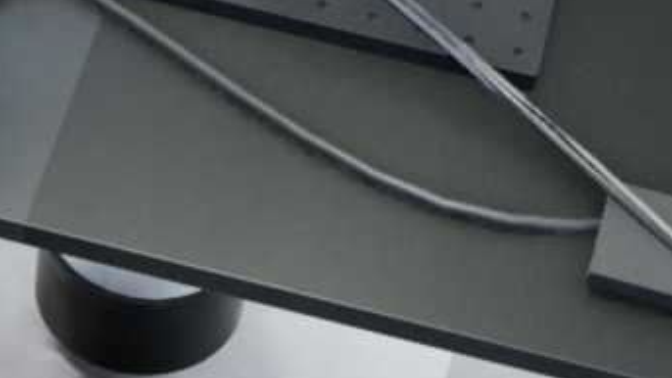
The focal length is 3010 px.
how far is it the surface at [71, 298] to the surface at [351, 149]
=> Just about 0.78 meters.
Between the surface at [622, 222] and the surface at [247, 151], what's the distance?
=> Roughly 0.19 meters.
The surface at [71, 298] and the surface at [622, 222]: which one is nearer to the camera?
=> The surface at [622, 222] is the nearer one.
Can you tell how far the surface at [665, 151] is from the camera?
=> 1.51 meters.
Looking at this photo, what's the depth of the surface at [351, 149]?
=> About 1.48 meters from the camera.
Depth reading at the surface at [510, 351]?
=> Close to 1.42 meters.
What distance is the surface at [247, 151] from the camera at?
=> Approximately 1.47 meters.
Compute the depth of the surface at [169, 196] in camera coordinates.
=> 1.45 meters.
